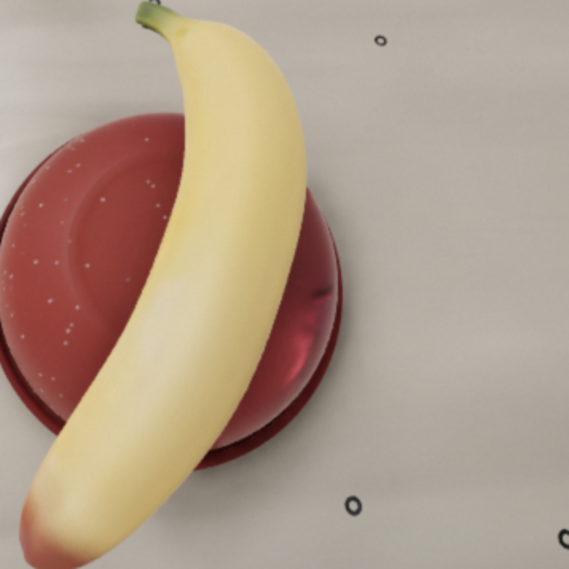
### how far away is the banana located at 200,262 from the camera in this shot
11 cm

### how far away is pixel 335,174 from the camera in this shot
23 cm

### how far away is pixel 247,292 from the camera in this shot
11 cm

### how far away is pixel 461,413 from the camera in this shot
23 cm

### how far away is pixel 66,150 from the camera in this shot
15 cm

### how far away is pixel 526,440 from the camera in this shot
24 cm

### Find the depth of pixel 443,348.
24 cm

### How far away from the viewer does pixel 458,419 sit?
23 cm

